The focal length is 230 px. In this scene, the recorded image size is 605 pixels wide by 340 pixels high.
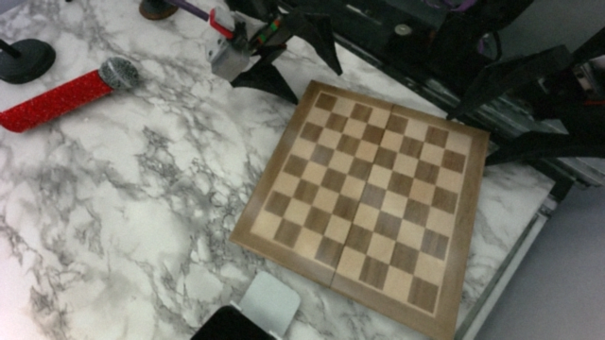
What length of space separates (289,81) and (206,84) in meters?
0.160

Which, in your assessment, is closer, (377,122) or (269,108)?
(377,122)

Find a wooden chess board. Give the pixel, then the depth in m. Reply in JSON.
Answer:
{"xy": [349, 154], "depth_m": 0.337}

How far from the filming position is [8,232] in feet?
1.155

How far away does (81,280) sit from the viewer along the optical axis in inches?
12.60

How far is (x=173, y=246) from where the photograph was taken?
12.97 inches

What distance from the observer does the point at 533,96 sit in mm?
284

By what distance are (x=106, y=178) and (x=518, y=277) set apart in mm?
658

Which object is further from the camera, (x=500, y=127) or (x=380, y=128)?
(x=500, y=127)

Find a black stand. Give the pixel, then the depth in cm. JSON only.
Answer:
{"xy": [23, 59], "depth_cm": 45.9}

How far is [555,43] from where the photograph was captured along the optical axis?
419 millimetres

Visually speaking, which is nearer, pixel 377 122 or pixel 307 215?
pixel 307 215

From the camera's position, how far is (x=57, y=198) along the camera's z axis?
1.206 feet

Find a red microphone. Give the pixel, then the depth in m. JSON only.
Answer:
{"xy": [28, 112], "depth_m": 0.391}

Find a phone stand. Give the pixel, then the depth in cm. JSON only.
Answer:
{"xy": [262, 295], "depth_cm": 29.3}

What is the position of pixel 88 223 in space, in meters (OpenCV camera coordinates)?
(-0.330, 0.082, 0.350)

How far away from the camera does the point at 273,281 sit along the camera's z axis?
0.976ft

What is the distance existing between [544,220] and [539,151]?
0.382 feet

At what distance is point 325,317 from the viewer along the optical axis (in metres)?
0.287

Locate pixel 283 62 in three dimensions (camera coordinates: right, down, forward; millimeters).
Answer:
(-38, -210, 444)

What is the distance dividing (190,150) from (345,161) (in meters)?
0.259
